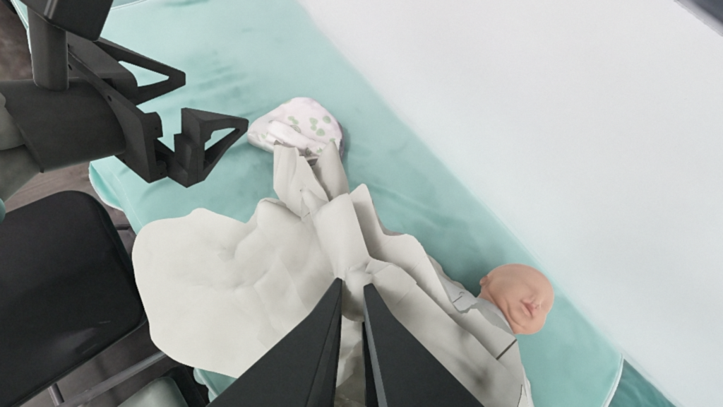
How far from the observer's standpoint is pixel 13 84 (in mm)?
146

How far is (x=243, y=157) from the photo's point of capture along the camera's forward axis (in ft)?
1.55

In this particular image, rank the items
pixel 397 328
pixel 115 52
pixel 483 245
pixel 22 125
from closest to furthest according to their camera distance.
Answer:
pixel 397 328, pixel 22 125, pixel 115 52, pixel 483 245

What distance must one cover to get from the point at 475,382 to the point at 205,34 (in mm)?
784

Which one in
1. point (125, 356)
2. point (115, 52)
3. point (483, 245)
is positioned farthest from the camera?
point (125, 356)

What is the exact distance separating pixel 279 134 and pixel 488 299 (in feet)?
1.49

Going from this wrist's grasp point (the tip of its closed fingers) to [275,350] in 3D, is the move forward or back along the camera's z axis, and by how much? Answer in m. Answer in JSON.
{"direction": "back", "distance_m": 0.054}

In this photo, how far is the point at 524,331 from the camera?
361 millimetres

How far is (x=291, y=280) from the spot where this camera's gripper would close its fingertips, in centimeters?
3.8

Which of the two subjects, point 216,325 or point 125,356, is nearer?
point 216,325

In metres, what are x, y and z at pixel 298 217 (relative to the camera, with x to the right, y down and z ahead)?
(-0.036, 0.008, 0.140)

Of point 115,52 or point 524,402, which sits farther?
point 115,52

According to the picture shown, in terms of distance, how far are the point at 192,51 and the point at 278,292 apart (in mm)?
658

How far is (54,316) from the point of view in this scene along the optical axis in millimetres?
504

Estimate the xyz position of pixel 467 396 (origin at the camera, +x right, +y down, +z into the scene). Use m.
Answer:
(0.019, 0.036, 0.045)

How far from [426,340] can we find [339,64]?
67.1 centimetres

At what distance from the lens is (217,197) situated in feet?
1.42

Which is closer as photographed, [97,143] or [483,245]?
[97,143]

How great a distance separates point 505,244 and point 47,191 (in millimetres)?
1605

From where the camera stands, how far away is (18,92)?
0.14 meters

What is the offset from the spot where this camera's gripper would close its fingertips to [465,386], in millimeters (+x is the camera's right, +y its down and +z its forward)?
(54, 49, 5)

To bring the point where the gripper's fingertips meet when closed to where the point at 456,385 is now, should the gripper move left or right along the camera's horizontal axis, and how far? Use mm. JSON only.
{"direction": "right", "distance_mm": 23}

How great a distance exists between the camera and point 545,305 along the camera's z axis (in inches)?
14.42

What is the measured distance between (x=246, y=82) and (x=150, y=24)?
0.839 feet

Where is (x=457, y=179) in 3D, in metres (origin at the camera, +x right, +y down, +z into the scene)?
(0.227, -0.058, 0.576)

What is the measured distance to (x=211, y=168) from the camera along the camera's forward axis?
0.23 meters

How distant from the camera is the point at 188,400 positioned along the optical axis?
2.387 feet
